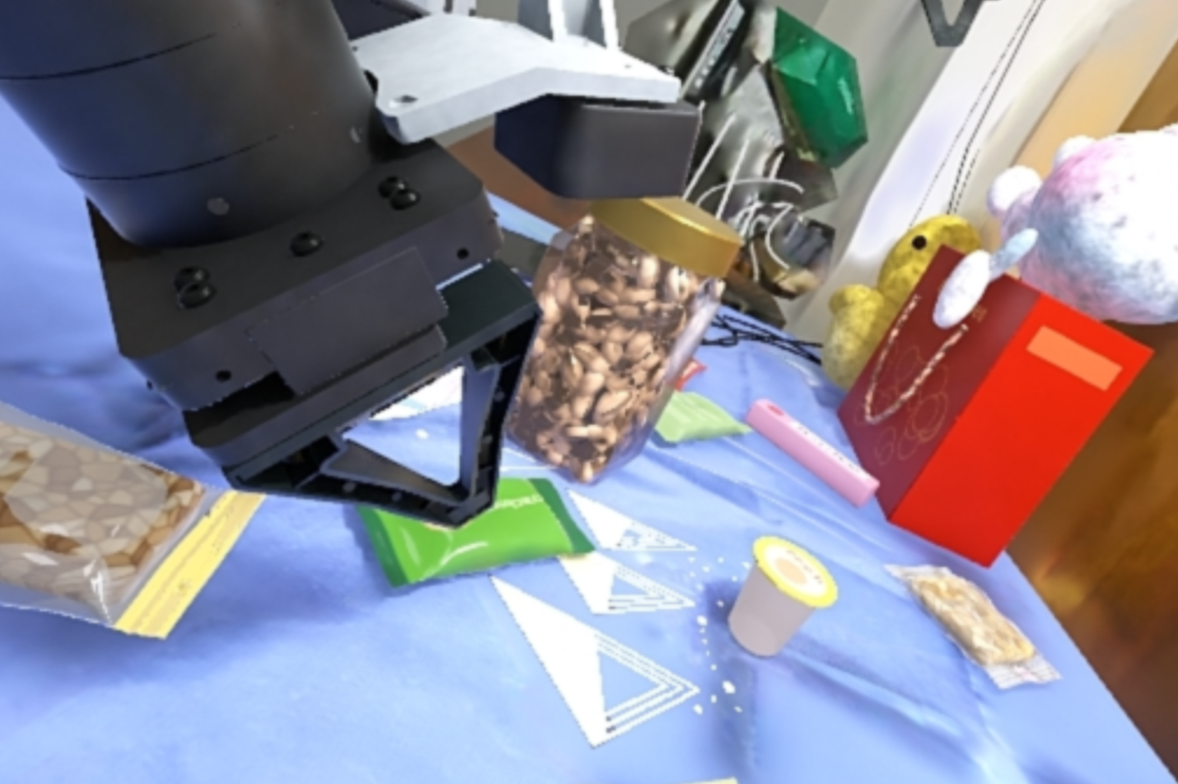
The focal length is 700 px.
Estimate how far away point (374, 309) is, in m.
0.13
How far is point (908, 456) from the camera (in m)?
0.51
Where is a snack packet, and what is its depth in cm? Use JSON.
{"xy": [33, 498], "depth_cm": 18.4}
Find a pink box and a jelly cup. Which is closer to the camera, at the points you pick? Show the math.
Pink box: pixel (817, 463), depth ≈ 50.6 cm
Jelly cup: pixel (780, 572), depth ≈ 28.8 cm
Depths: 28.8 < 50.6
Closer: jelly cup
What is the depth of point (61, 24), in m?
0.10
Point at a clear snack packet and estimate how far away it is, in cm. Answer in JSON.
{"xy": [964, 614], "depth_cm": 38.7}
